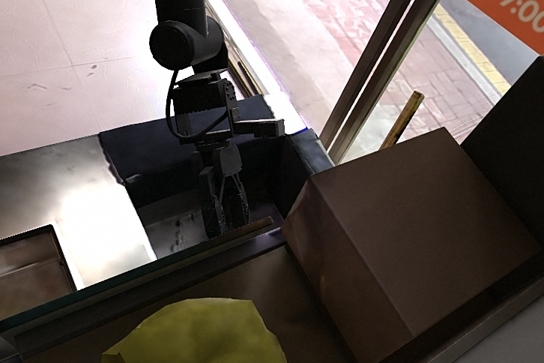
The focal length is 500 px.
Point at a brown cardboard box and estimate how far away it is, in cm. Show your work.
Pixel: (427, 215)
Endpoints: (315, 289), (482, 173)
Size in the image = √((482 - 315)² + (289 - 173)²) = 203 px
Real size ≈ 22.4 cm
Distance from the camera = focal length · real size / size in the image = 500 · 22.4 / 203 = 55.2 cm
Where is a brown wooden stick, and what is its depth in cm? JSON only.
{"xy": [414, 98], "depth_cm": 137.3}
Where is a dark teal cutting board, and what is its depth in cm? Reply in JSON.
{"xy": [193, 252], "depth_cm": 46.9}
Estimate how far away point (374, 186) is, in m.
0.503
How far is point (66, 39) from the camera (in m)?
2.006
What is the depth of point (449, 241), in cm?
49.5
